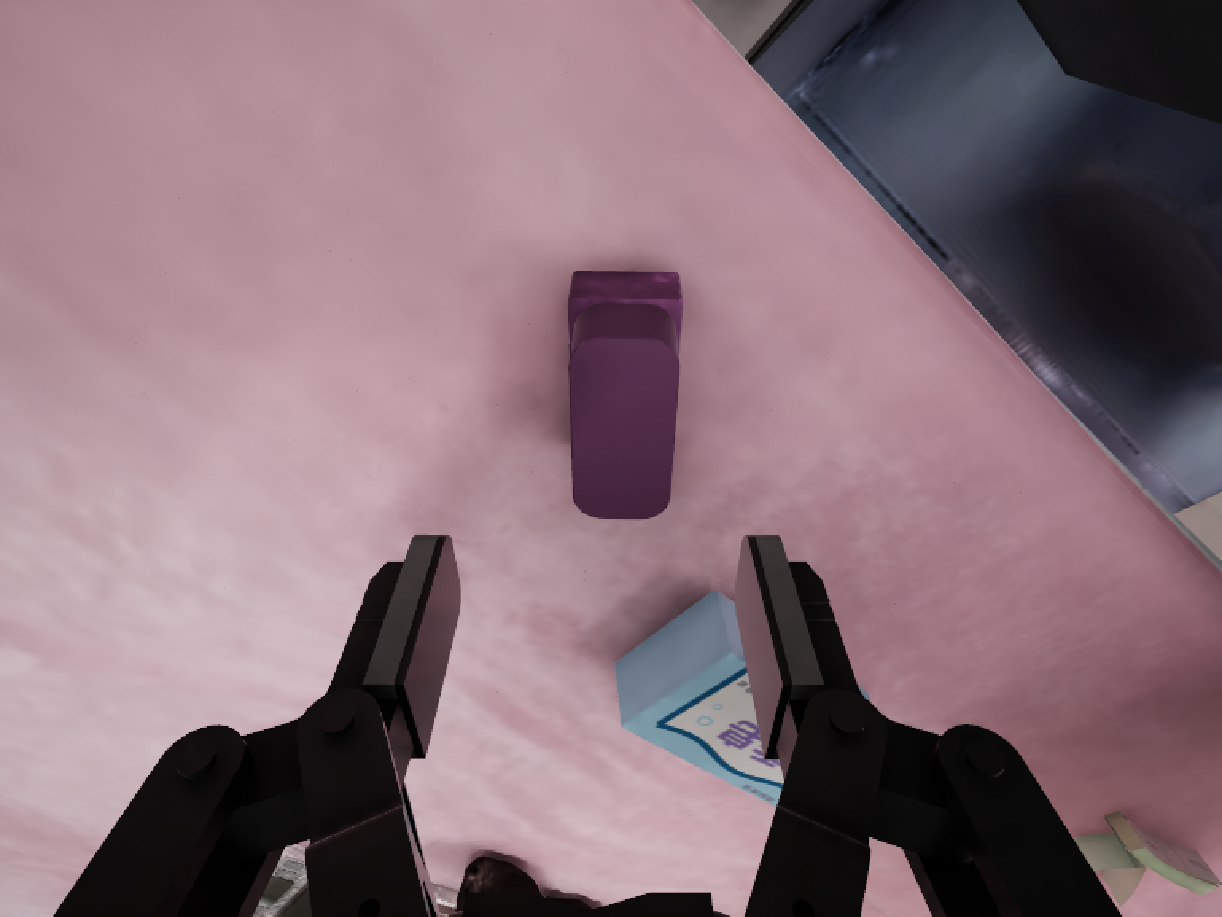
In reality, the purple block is 28 millimetres wide.
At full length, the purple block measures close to 71 millimetres.
